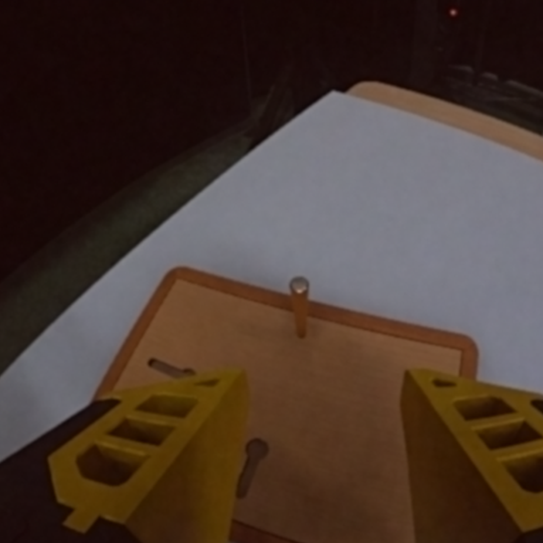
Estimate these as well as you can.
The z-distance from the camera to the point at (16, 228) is 84.1 cm.
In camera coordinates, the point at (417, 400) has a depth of 7.7 cm.
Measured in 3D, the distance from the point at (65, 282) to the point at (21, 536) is 116.6 cm.
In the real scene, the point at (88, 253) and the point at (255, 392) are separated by 110.0 cm, point to point.
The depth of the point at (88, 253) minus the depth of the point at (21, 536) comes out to 105.7 cm.
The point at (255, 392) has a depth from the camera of 16.0 cm.
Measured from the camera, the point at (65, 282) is 102.1 cm away.
